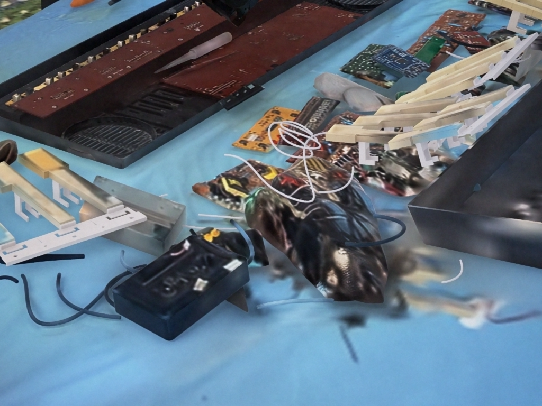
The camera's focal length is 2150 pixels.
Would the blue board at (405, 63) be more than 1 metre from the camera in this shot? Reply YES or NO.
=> YES.
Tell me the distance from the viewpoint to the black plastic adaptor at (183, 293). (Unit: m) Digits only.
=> 1.98
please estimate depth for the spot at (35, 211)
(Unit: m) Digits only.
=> 2.19
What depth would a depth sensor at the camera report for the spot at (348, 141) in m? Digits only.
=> 2.20
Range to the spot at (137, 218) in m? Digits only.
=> 2.13
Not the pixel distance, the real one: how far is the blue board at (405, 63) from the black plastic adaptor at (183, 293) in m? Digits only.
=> 0.61
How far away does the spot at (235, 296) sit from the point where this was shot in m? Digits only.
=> 2.02
